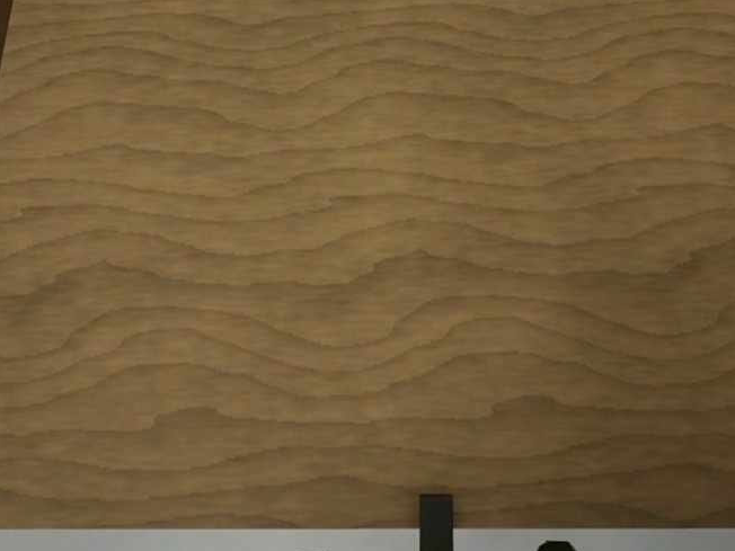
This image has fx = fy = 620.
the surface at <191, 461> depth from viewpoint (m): 0.118
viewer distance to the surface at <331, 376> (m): 0.120
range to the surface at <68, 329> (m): 0.126
